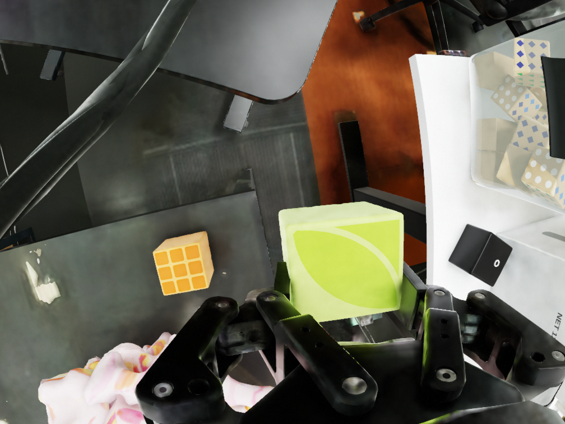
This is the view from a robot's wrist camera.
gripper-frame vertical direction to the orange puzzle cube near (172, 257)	down
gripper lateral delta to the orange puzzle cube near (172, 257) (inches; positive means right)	-6
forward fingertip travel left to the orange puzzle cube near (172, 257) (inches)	6
